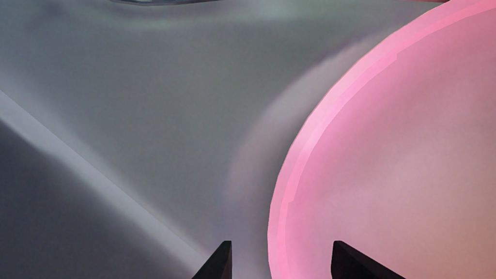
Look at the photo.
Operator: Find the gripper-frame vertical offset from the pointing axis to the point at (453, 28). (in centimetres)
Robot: up 8.1 centimetres
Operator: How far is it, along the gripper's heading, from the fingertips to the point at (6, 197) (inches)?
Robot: 0.5 inches
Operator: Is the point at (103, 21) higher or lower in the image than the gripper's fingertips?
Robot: higher
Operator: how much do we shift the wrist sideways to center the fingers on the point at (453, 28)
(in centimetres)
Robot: right 5.8 centimetres
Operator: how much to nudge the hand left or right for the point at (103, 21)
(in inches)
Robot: left 3.2 inches
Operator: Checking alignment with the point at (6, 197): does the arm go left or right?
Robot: left
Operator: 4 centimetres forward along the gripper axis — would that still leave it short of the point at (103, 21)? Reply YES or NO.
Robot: YES
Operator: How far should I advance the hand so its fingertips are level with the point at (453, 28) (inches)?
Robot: 0.6 inches
